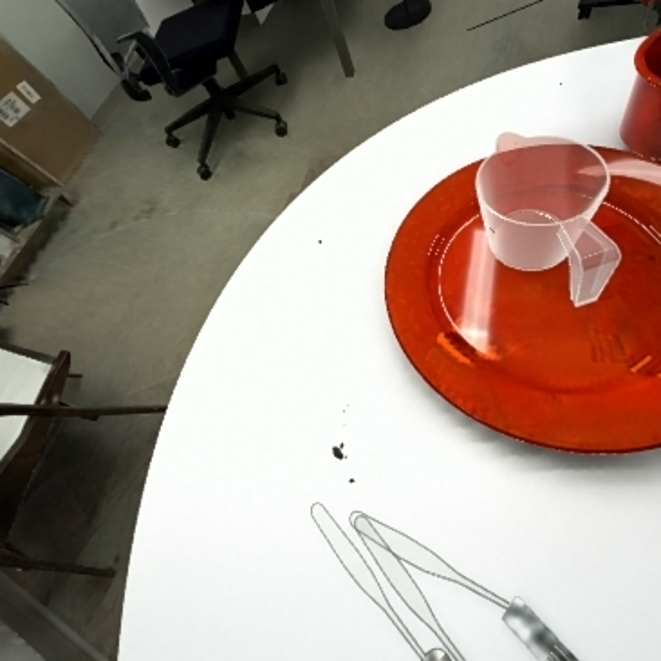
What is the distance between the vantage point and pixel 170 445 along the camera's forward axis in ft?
1.305

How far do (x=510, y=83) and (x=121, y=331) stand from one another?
60.55 inches

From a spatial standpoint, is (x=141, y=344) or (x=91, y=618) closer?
(x=91, y=618)

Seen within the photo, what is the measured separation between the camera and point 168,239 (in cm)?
161.1

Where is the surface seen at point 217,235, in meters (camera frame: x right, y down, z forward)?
(-0.482, -0.433, 1.520)

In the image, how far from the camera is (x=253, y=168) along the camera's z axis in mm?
1596

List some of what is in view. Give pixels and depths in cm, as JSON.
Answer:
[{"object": "fork", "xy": [515, 618], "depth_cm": 27.7}, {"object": "clear plastic measuring cup", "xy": [551, 192], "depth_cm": 30.6}]

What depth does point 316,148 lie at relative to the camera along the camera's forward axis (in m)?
1.510

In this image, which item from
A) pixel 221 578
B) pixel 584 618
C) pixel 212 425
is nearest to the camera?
pixel 584 618

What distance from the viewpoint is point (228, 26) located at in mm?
1287

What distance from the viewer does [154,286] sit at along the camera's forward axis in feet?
5.038

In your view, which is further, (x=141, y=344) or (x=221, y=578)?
(x=141, y=344)

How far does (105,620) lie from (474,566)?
1237 mm

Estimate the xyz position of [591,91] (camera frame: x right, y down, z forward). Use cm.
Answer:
(27.9, -26.5, 37.0)

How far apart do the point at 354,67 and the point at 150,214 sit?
1221 millimetres

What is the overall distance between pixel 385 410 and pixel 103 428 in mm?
1339

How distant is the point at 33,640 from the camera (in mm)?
1131

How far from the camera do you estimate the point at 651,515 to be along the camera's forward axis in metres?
0.271
